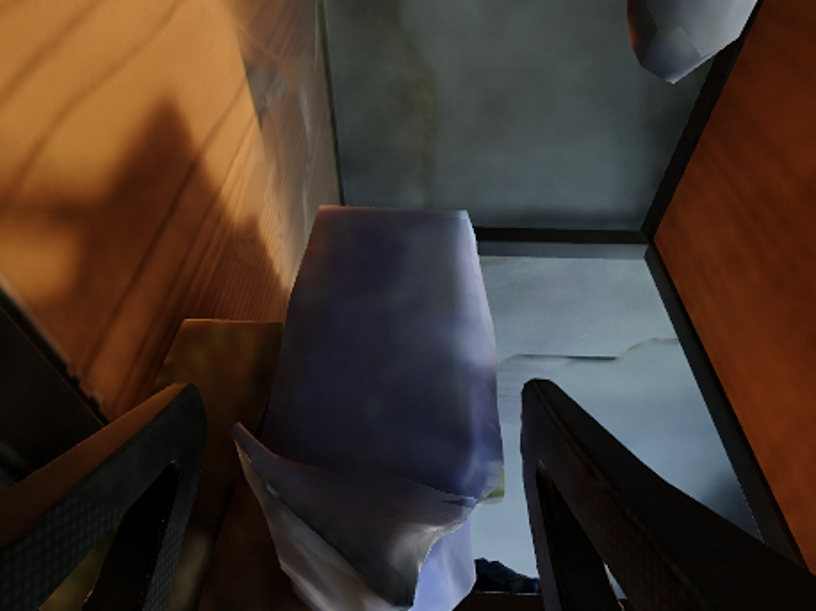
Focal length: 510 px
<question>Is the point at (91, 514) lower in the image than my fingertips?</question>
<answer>Yes</answer>
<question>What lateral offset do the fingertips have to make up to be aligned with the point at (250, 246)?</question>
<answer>Left: 52 mm</answer>
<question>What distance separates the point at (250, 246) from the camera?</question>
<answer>209 mm</answer>
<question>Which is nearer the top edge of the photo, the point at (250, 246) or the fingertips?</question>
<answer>The point at (250, 246)</answer>
